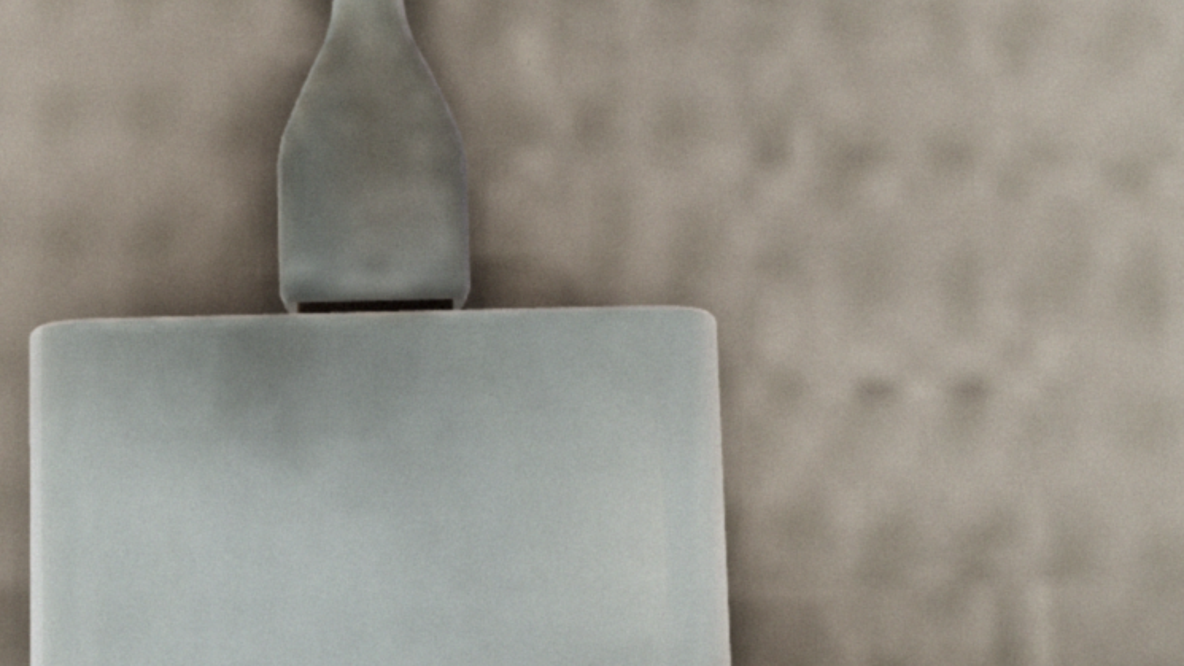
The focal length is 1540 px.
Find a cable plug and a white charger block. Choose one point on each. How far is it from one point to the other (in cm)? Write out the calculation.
Cable plug: at (377, 175), depth ≈ 11.8 cm
White charger block: at (361, 601), depth ≈ 10.5 cm
Offset across the image ≈ 3.1 cm
Depth offset = 11.8 − 10.5 = 1.3 cm
Distance = √(offset across the image² + depth offset²) = √(3.1² + 1.3²) = 3.4 cm
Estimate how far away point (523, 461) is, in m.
0.105
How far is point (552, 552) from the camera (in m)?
0.105
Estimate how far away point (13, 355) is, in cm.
13.5
